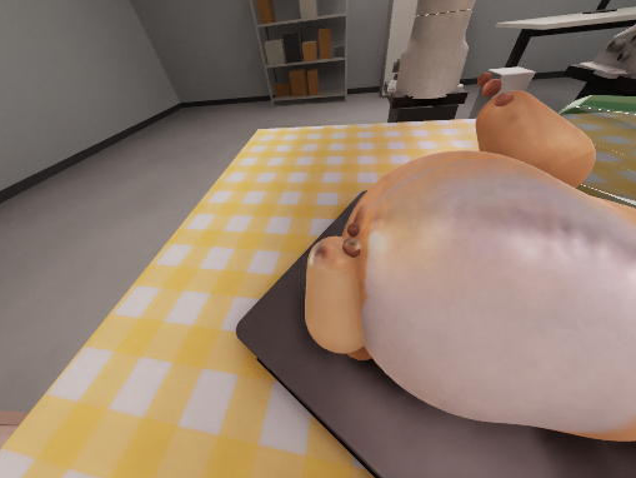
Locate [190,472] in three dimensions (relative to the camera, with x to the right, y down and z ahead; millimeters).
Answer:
(-71, 129, 112)

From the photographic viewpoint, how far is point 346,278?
81 mm

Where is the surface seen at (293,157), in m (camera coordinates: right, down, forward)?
(-0.046, -0.153, 0.371)

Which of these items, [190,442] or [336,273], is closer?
[336,273]

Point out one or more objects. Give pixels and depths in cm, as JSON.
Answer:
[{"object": "orange plush animal", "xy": [545, 293], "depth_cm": 5.3}]

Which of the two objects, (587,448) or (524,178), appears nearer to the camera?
(524,178)

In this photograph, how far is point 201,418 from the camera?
12.7 cm

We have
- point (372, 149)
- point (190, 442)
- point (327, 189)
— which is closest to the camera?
point (190, 442)

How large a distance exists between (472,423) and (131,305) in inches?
10.55

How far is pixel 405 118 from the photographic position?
0.521 metres

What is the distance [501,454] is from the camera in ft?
0.312

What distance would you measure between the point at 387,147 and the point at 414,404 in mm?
370

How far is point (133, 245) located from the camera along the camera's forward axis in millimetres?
1320

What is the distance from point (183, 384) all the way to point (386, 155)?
1.249 feet

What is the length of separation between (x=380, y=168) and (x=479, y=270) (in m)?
0.289

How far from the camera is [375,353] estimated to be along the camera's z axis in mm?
87

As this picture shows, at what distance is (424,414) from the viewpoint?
0.351ft

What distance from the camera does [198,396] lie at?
0.444 feet
